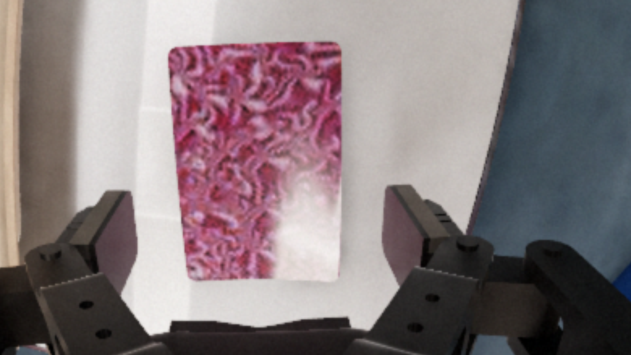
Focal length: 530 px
Query: For this frame, decide whether the end effector is aligned with the pink patterned rectangle located at [285, 128] to within 0.93 cm.
Result: no
Query: Operator question: is the spot at [463, 38] on the right of the gripper?
Result: yes
Query: Is the spot at [183, 81] to your left, gripper-wise?
Result: yes
Query: distance from camera to the pink patterned rectangle located at [285, 128]?
Result: The camera is 17.8 cm from the pink patterned rectangle located at [285, 128].
Query: Is the spot at [228, 183] found on the right side of the jaws from the camera's view?
Result: no
Query: How far should the fingers shift up or down, in the wrist frame, to be in line with the spot at [183, 81]?
Result: Estimate: 3.5 cm up.
